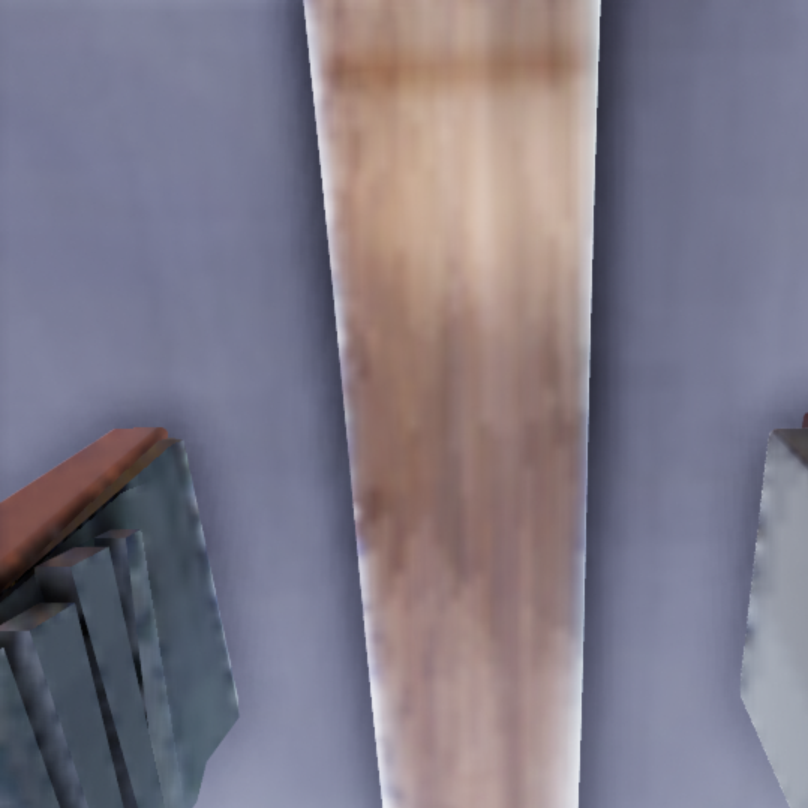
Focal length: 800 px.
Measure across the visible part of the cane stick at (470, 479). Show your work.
True span ≈ 1.9 cm
Edge pixels: (350, 479), (587, 479)
Apparent span = 587 − 350 = 237 px
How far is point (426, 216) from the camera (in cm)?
5.1
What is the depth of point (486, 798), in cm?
7.0
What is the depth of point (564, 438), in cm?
6.0
